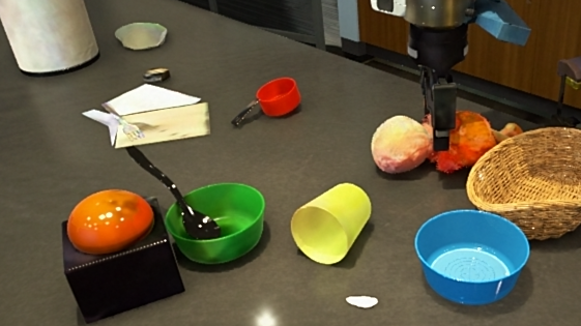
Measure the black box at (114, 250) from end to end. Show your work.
True size ≈ 13.1 cm
Edges: (96, 193), (134, 308)
Size in pixels = √((134 − 96)² + (308 − 193)²) = 121 px
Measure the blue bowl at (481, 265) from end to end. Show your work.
True size ≈ 11.7 cm
Edges: (419, 230), (516, 279)
Size in pixels = √((516 − 419)² + (279 − 230)²) = 109 px
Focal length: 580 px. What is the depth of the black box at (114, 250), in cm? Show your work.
Depth = focal length × true size / size in pixels = 580 × 13.1 / 121 = 62.8 cm
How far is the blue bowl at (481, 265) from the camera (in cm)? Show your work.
Depth = focal length × true size / size in pixels = 580 × 11.7 / 109 = 62.3 cm
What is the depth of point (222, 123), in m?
1.004
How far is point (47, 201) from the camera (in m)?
0.831
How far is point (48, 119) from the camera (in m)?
1.064
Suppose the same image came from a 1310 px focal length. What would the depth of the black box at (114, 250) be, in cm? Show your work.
Depth = focal length × true size / size in pixels = 1310 × 13.1 / 121 = 141.8 cm
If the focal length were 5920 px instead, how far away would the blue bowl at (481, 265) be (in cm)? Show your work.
Depth = focal length × true size / size in pixels = 5920 × 11.7 / 109 = 635.4 cm
